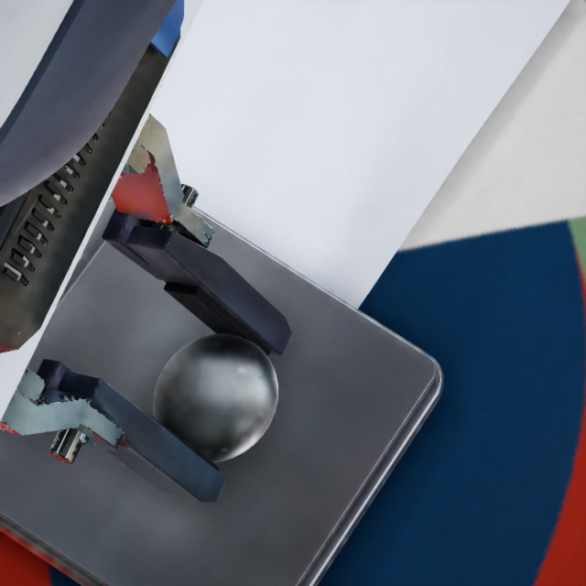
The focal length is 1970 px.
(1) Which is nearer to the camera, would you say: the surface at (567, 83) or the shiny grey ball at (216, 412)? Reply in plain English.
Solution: Out of the surface at (567, 83) and the shiny grey ball at (216, 412), closest to the camera is the shiny grey ball at (216, 412).
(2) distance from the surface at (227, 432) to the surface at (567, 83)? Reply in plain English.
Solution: The distance separating the surface at (227, 432) and the surface at (567, 83) is roughly 6.5 in.
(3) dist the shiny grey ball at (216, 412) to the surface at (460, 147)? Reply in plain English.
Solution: Measured point to point, the shiny grey ball at (216, 412) and the surface at (460, 147) are 4.9 in apart.
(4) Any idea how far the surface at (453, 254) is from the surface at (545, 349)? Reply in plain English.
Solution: Between the surface at (453, 254) and the surface at (545, 349), the distance is 1.5 in.
